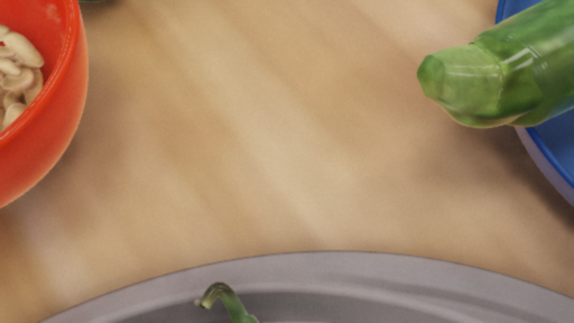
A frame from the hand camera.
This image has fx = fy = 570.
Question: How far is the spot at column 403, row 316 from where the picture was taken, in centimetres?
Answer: The depth is 18 centimetres.

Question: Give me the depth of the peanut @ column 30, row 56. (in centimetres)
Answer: About 21 centimetres from the camera.

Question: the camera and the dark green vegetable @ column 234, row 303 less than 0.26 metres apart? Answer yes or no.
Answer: Yes.

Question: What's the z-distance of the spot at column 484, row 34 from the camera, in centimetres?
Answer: Roughly 18 centimetres.

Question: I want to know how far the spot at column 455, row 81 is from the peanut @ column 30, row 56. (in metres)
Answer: It comes to 0.15 metres.

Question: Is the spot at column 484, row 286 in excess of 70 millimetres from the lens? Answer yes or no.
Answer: Yes.

